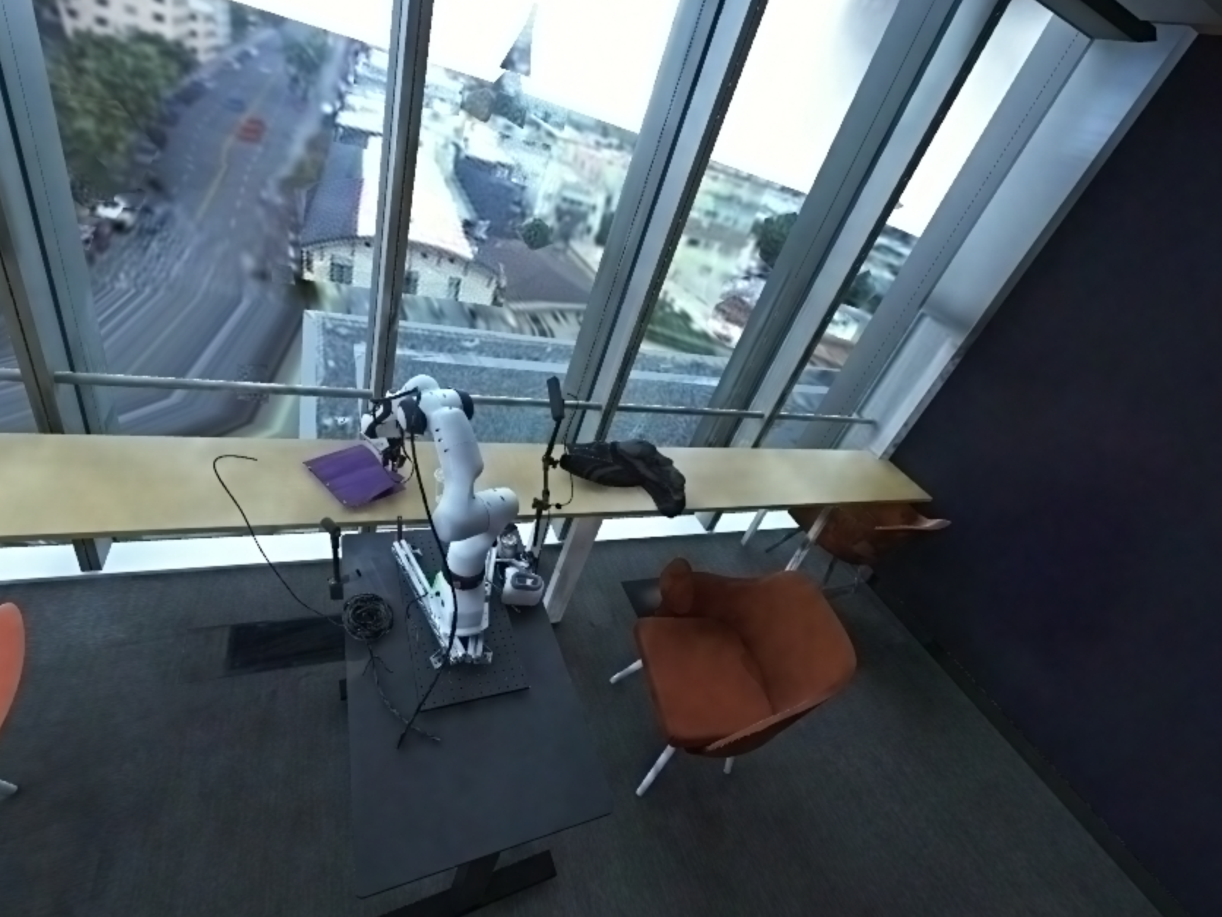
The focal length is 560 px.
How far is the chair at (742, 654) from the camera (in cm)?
209.5
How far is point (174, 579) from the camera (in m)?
2.320
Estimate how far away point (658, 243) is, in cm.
226.8
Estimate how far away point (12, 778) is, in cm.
167.0
